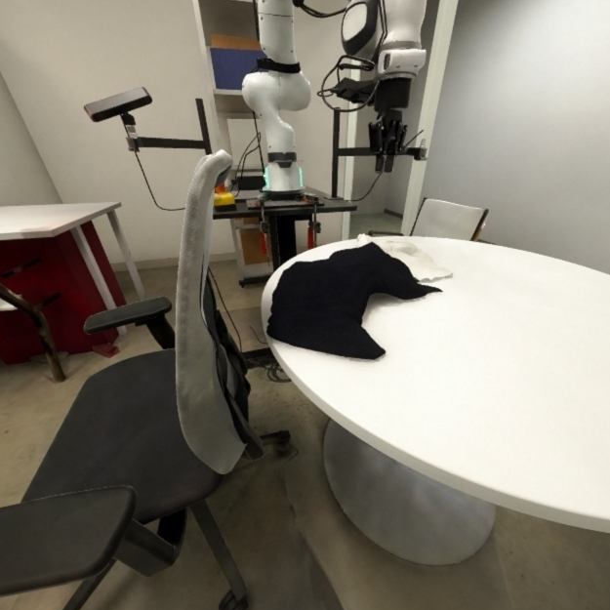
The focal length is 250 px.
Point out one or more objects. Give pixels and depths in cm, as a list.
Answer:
- black cloth (330, 297): 45.9 cm

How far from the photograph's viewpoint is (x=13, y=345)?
4.509 ft

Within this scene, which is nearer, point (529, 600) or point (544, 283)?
point (544, 283)

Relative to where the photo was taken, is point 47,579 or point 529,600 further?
point 529,600

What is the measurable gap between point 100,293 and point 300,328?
5.204ft

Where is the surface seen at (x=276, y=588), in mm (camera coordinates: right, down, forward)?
(-70, 736, 682)

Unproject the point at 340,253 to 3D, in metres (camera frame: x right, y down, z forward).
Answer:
(0.090, -0.131, 0.612)

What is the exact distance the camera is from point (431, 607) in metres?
0.640

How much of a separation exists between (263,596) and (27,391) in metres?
1.408

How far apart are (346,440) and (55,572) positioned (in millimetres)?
848

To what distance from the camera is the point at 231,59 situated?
4.830 feet

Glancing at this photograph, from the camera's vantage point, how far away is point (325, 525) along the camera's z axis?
0.785 meters

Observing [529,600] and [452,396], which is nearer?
[452,396]

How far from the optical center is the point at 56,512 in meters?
0.364

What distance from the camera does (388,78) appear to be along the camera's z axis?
0.469 m

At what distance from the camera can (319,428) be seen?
1.050 m

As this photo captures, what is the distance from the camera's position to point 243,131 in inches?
65.52

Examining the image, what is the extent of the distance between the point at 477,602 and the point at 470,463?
2.473ft
